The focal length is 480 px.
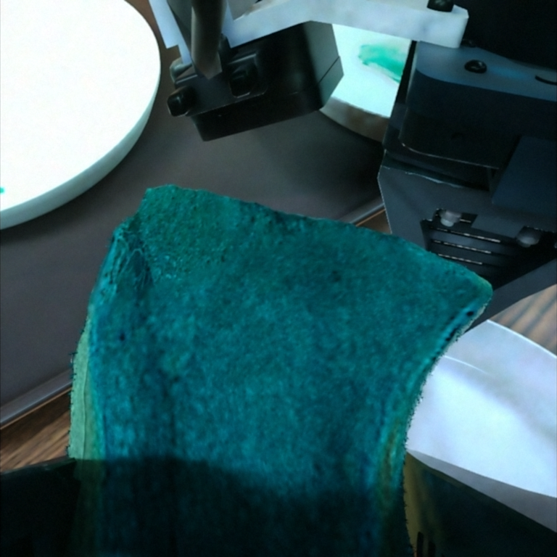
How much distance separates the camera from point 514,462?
162 millimetres

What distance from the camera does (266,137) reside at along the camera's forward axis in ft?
0.797

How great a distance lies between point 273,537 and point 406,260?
0.156 feet

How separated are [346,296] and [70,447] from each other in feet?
0.165

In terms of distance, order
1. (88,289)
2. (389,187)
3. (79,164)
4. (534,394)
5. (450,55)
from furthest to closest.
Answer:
(79,164), (88,289), (534,394), (389,187), (450,55)

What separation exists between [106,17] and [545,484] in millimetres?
309

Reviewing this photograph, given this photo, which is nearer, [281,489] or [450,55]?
[281,489]

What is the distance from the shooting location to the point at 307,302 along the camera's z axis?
0.254ft

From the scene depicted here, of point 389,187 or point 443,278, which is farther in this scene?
point 389,187

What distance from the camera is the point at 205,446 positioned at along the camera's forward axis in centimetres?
7.1

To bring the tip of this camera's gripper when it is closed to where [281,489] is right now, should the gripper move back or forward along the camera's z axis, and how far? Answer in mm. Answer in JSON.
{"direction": "back", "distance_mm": 20}

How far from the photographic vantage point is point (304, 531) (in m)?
0.064

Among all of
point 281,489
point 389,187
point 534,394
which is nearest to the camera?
point 281,489

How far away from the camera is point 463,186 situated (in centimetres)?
11.6

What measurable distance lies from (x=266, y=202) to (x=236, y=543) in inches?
6.77

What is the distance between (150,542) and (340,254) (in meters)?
0.052

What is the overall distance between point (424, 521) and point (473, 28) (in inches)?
3.78

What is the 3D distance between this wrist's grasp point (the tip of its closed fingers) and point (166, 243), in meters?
0.046

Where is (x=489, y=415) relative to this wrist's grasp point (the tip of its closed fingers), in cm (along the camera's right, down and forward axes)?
(8.0, 1.2, 8.5)

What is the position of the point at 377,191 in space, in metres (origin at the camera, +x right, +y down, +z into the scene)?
(0.047, -0.041, 0.226)

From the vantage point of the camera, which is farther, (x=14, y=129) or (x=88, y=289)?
(x=14, y=129)

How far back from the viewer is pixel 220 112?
0.445 feet

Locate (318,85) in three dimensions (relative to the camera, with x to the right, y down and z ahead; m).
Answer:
(0.011, -0.052, 0.128)

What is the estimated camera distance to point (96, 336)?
85 mm

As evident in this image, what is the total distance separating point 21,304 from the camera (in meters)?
0.191

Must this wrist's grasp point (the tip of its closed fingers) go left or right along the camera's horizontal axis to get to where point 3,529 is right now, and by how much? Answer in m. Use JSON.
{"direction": "left", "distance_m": 0.025}

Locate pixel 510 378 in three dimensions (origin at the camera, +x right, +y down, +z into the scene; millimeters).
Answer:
(84, 36, 173)
